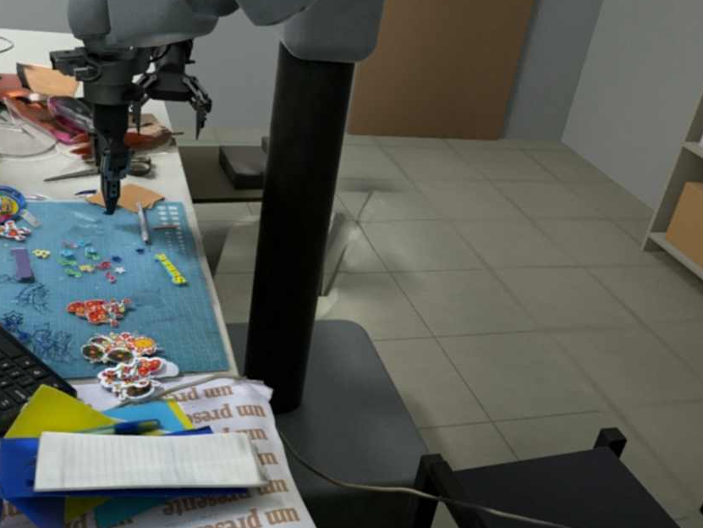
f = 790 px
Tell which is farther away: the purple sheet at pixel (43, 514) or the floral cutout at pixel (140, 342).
floral cutout
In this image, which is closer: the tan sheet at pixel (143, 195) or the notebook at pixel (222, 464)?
notebook
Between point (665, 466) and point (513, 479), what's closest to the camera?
point (513, 479)
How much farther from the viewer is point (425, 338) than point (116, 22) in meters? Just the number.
1.48
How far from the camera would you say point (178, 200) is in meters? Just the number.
1.29
